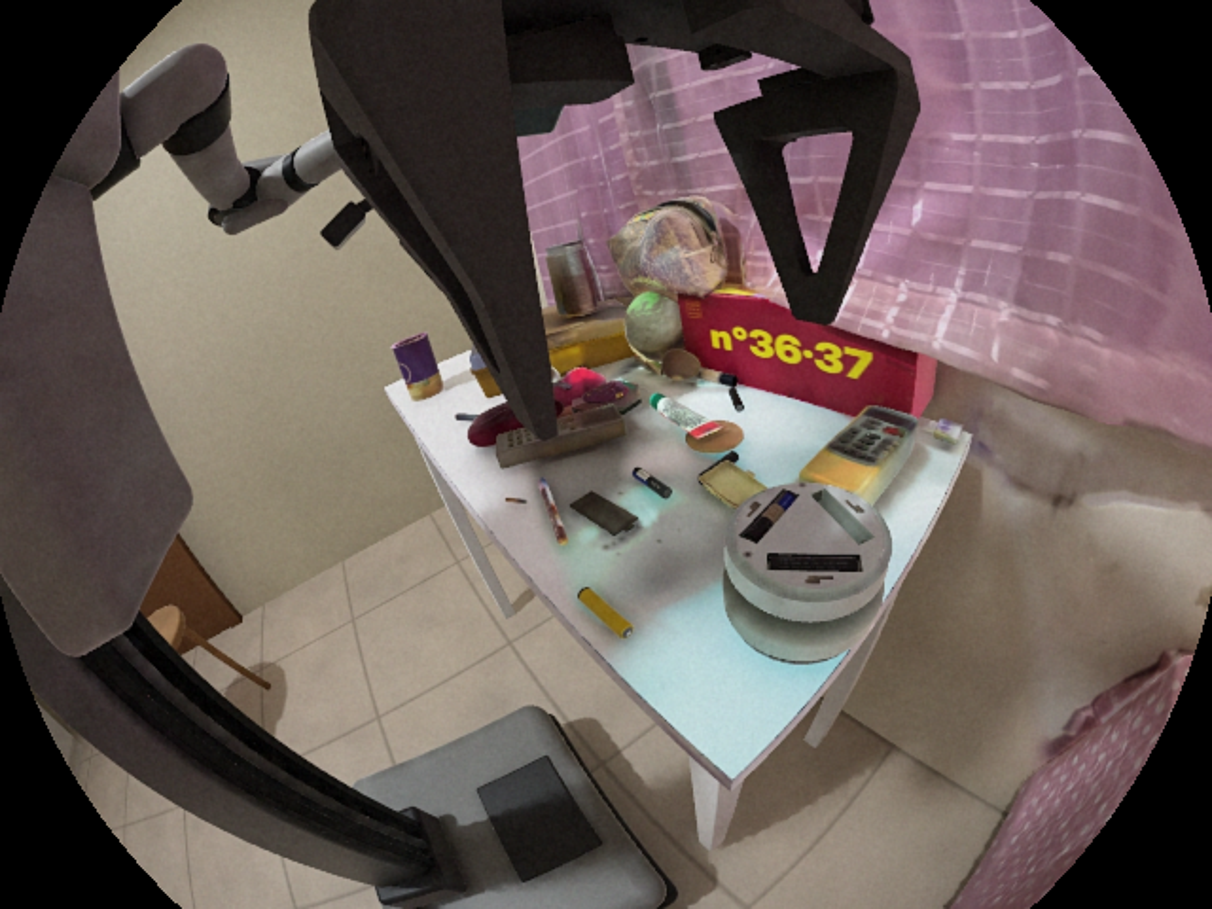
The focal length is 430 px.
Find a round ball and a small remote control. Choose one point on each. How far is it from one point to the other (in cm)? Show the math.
Round ball: at (642, 334), depth ≈ 53.0 cm
Small remote control: at (510, 442), depth ≈ 42.9 cm
Difference in the image plane ≈ 20.2 cm
Depth difference = 53.0 − 42.9 = 10.1 cm
Distance = √(difference in the image plane² + depth difference²) = √(20.2² + 10.1²) = 22.6 cm
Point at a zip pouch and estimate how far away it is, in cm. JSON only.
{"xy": [671, 256], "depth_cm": 45.6}
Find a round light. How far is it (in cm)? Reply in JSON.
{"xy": [843, 517], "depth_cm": 21.0}
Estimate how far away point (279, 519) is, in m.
1.333
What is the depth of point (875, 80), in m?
0.061
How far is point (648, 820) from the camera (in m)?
0.630
